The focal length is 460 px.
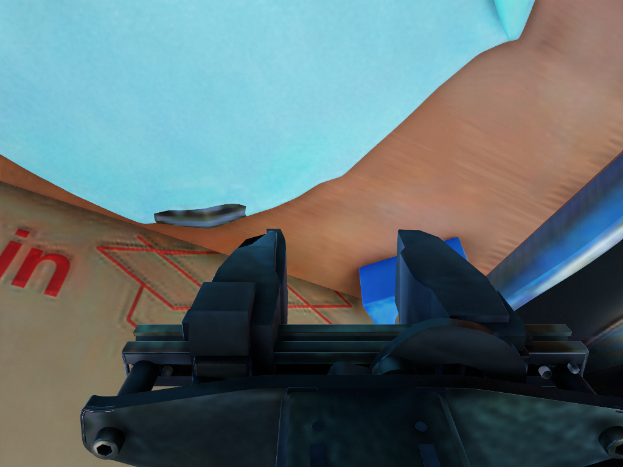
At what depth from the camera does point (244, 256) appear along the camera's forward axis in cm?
11.6

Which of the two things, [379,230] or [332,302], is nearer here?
[379,230]

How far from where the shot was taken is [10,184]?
22.9 centimetres

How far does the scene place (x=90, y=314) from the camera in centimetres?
21.6

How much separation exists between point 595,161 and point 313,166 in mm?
136

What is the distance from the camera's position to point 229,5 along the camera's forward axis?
0.170 meters

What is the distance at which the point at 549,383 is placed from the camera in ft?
0.325

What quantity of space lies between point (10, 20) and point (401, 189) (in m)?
0.180

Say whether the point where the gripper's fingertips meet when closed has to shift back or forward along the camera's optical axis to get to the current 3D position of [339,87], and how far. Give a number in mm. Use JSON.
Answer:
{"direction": "forward", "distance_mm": 50}

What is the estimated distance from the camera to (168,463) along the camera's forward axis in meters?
0.084

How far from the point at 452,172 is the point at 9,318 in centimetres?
21.4

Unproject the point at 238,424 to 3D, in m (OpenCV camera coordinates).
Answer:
(-0.013, 0.034, 0.081)

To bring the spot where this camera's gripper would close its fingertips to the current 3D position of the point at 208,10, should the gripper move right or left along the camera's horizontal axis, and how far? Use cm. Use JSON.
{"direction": "left", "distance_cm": 4.8}

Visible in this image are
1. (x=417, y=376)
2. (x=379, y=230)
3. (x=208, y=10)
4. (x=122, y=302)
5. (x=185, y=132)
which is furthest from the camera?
(x=379, y=230)

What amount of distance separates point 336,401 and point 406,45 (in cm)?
15.0

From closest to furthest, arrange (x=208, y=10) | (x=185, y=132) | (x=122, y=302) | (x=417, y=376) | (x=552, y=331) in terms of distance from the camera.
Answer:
1. (x=417, y=376)
2. (x=552, y=331)
3. (x=208, y=10)
4. (x=185, y=132)
5. (x=122, y=302)

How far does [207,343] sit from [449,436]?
48mm

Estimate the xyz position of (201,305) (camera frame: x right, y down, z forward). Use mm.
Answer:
(-22, 15, 92)

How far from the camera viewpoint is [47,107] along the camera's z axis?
19.8 cm

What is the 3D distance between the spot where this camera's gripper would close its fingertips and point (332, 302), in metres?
0.147

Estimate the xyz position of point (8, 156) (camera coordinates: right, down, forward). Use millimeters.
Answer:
(-142, -36, 214)

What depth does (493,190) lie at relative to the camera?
23.1 cm

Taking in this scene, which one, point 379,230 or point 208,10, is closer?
point 208,10

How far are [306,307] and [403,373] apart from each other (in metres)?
0.193

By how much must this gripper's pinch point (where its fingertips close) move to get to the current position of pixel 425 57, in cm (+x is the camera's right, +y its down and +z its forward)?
(3.7, -8.1, 4.1)

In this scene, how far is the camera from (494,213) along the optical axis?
0.241 metres
